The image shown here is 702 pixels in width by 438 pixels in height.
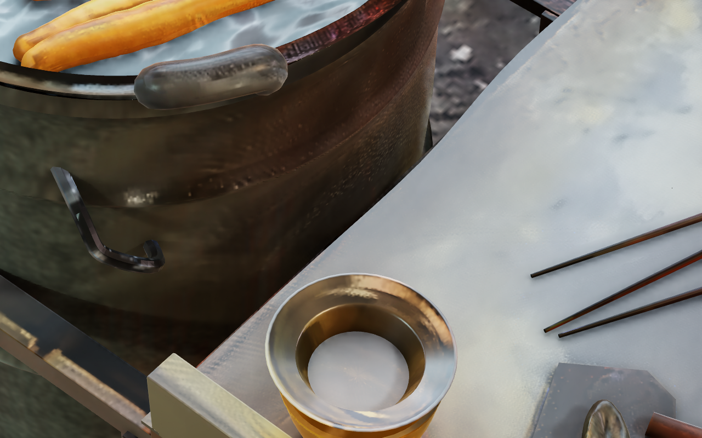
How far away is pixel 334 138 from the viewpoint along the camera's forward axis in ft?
7.425

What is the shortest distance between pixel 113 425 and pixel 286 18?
0.387m

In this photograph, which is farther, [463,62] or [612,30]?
[463,62]

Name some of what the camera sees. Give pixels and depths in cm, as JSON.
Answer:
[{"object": "chopstick", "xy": [675, 297], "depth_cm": 207.5}, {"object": "round metal container", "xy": [327, 328], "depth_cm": 198.6}]

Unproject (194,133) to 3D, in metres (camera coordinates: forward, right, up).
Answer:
(2.173, -0.131, 0.072)

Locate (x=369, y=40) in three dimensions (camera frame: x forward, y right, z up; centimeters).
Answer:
(221.5, 1.6, 15.2)

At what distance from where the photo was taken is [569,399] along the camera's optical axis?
6.609ft

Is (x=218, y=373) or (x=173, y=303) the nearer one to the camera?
(x=218, y=373)

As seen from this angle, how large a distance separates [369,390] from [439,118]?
1.313m

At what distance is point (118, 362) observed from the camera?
227.1cm

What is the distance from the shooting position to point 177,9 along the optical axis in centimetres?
216.8

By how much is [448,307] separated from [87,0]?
41.9cm

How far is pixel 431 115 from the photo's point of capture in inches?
128.07

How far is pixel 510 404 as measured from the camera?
6.621 ft

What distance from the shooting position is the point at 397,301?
6.514 feet

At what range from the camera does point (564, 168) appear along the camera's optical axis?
2.167 meters

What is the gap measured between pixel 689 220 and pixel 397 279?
246mm

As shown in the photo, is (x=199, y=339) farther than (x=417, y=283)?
Yes
